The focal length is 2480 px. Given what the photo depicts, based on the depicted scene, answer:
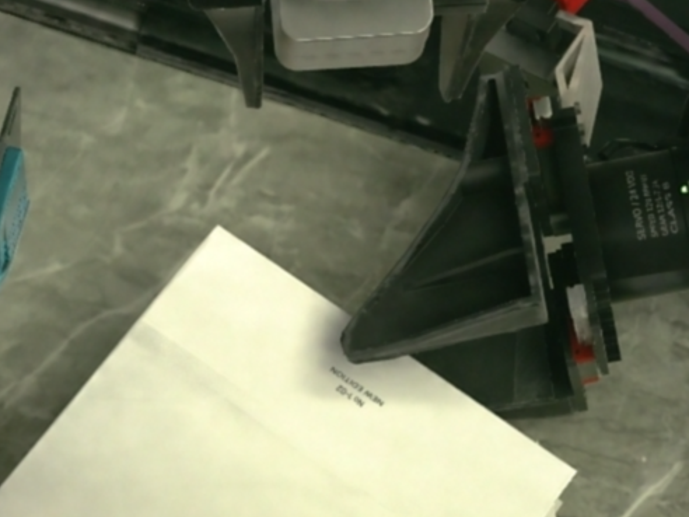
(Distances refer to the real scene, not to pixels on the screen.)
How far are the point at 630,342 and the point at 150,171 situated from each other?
224mm

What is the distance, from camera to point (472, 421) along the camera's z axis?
0.965 metres

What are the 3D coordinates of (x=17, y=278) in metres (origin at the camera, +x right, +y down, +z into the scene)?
(-0.141, 0.008, 1.071)

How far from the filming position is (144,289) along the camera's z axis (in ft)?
3.519

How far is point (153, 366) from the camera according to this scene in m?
0.967

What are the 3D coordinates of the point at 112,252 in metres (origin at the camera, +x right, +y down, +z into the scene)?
(-0.101, -0.002, 1.079)

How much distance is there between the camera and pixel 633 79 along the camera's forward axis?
1127mm

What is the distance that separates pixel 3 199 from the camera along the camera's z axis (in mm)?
744

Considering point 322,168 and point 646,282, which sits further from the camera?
point 322,168

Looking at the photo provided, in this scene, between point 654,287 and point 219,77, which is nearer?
point 654,287

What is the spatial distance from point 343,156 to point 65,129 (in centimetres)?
12.4

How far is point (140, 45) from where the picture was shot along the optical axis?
1.131 m

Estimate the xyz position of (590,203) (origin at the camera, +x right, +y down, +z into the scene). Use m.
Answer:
(0.095, -0.021, 0.958)

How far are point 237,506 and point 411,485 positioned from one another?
6.7 centimetres

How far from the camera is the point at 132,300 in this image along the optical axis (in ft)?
3.510

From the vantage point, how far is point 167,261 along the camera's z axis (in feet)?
3.539

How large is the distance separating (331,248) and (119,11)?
0.150 m

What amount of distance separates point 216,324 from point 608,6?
0.278 metres

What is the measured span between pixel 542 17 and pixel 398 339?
6.23 inches

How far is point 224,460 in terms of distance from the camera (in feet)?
3.126
